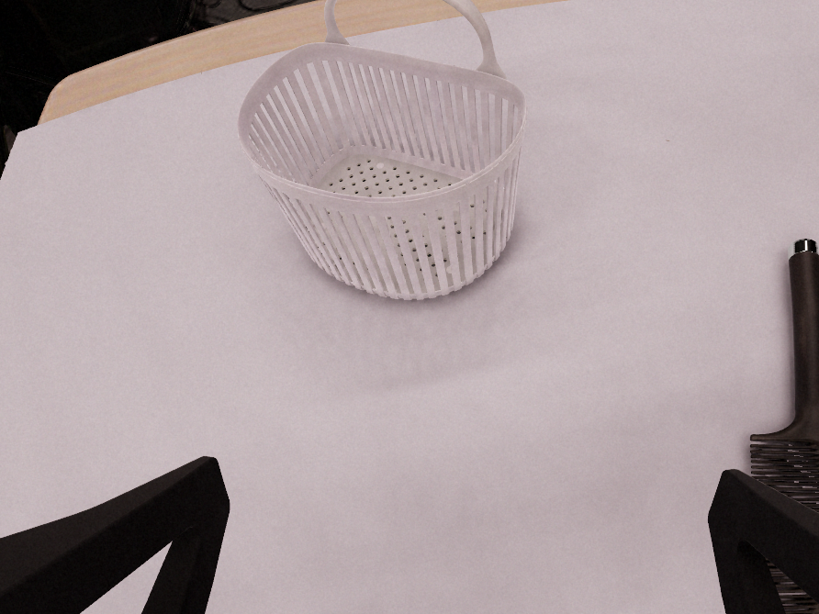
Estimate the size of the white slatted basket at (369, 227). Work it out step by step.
Actual size: about 12.1 cm
Opposite edges: (281, 211), (502, 70)
Apparent size = sqrt((502 - 281)^2 + (211 - 70)^2) = 262 px
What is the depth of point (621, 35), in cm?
41.1
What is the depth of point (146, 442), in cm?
27.2
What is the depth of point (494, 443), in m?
0.270
